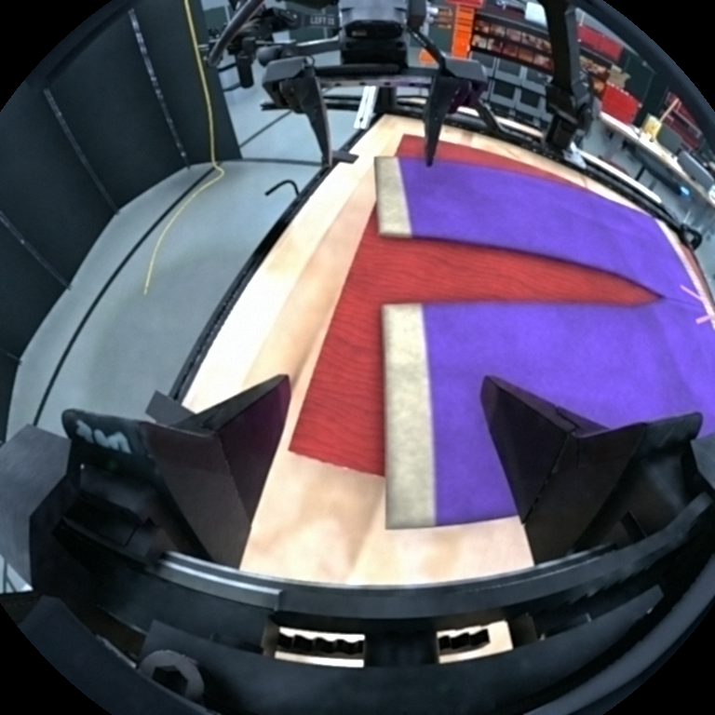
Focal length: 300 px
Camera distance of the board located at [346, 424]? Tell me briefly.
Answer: Roughly 0.152 metres from the viewpoint.
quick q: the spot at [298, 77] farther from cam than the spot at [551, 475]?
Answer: Yes
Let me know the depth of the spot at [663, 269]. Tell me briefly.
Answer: Around 0.198 metres.
